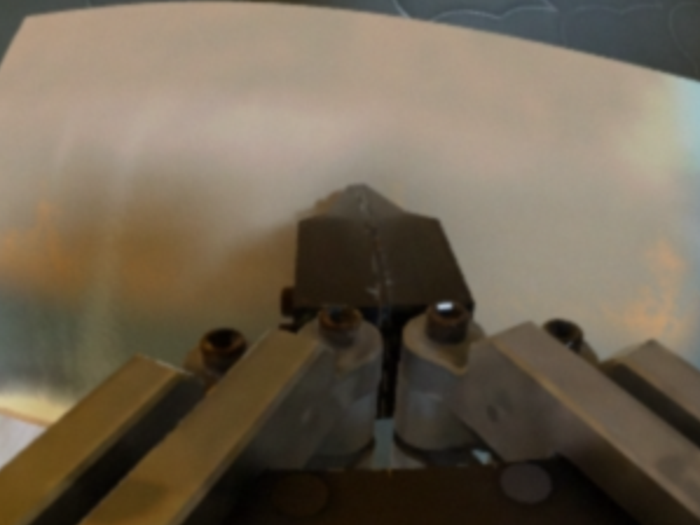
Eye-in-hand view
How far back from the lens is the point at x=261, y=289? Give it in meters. 0.130 meters
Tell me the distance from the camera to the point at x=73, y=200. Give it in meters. 0.135 meters
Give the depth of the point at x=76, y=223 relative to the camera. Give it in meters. 0.135 meters
